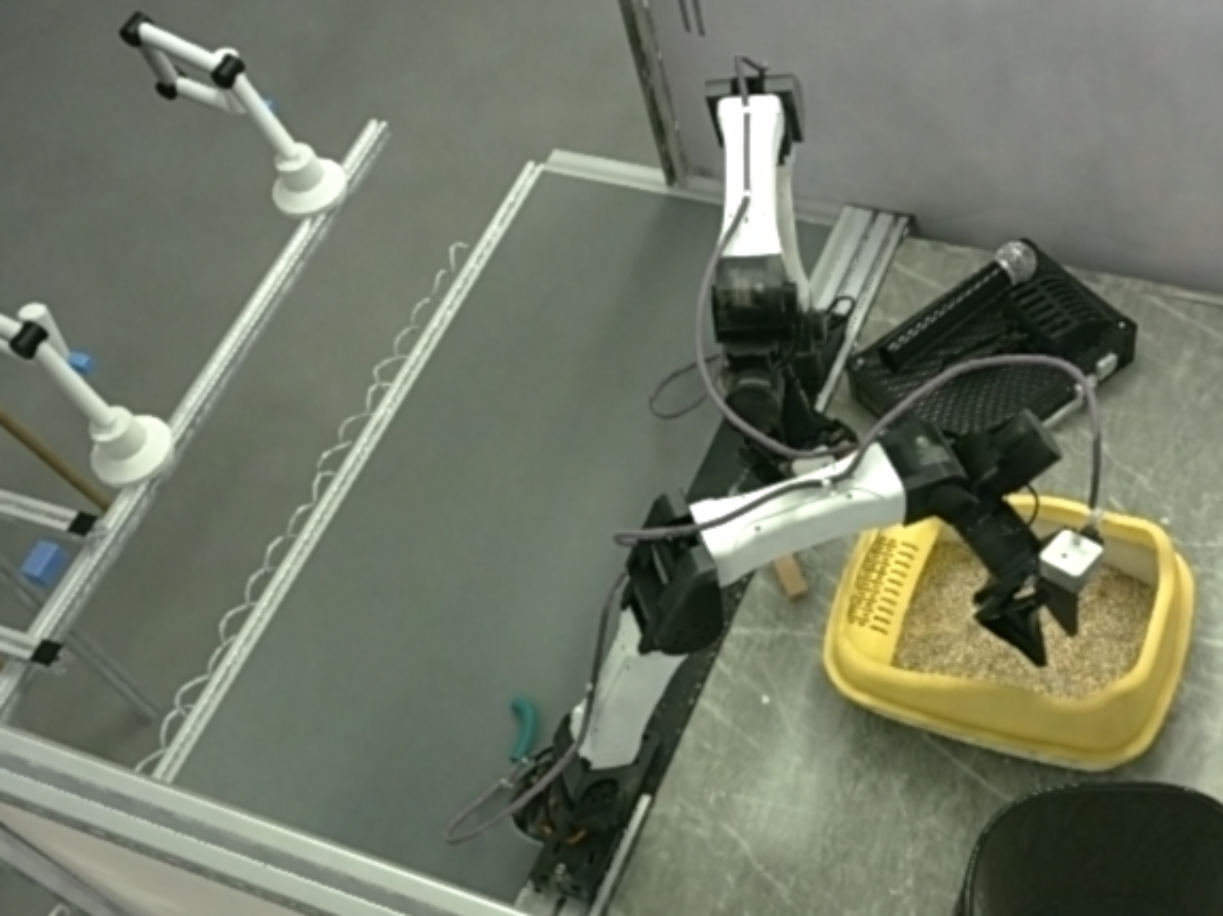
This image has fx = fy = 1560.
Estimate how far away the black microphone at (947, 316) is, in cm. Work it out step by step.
True size ≈ 22.9 cm
Edges: (886, 365), (1030, 251)
Apparent size = sqrt((1030 - 886)^2 + (365 - 251)^2) = 184 px
Distance from the camera = focal length * true size / apparent size = 1560 * 22.9 / 184 = 194.2 cm
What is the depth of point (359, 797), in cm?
172.8
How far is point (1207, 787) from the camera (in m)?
1.61
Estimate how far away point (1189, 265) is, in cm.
197.7
